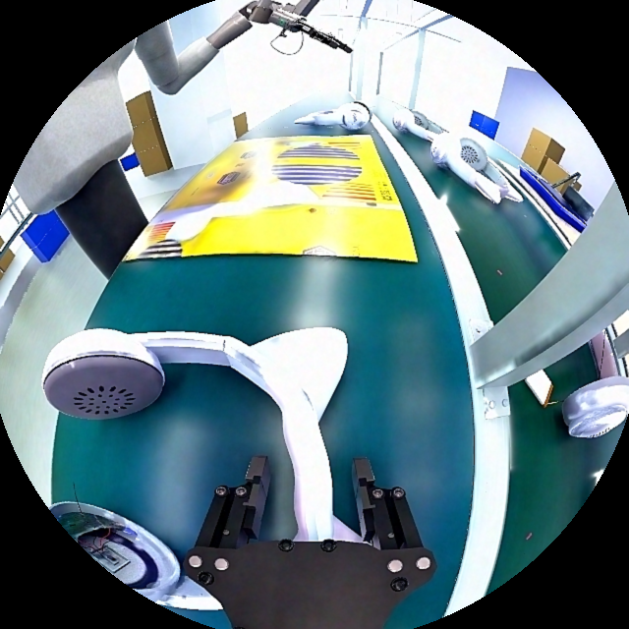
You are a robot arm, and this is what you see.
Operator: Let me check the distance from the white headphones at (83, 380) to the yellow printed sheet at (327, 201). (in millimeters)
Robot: 295mm
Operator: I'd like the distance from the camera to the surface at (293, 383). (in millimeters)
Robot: The surface at (293, 383) sits about 114mm away.
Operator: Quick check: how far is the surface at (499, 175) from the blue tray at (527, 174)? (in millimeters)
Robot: Just about 327mm.
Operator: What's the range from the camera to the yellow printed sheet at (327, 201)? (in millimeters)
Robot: Somewhere near 261mm.
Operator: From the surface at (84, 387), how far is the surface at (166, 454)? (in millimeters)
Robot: I get 77mm.
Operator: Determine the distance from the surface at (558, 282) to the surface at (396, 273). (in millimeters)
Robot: Straight line: 145mm.
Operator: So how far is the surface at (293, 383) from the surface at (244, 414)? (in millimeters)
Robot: About 54mm, straight-line.
